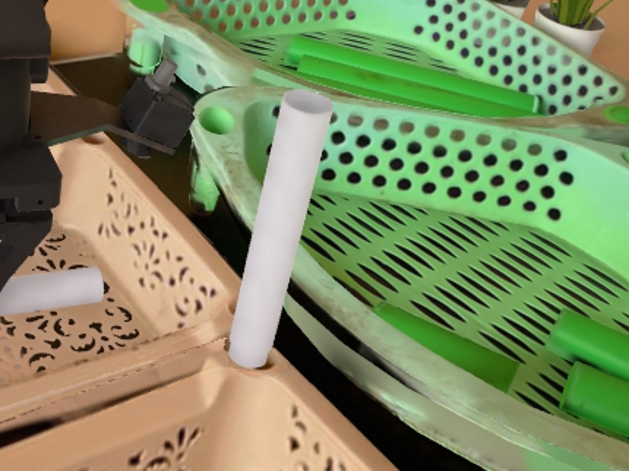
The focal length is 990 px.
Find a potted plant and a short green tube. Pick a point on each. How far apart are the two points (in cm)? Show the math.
Potted plant: pixel (571, 3), depth ≈ 79.0 cm
Short green tube: pixel (609, 392), depth ≈ 48.3 cm
Gap in the image plane ≈ 27.4 cm
Depth gap = 79.0 − 48.3 = 30.7 cm
Distance = √(gap in the image plane² + depth gap²) = √(27.4² + 30.7²) = 41.1 cm
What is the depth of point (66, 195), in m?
0.566
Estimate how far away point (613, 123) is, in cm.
65.8
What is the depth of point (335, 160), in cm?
63.6
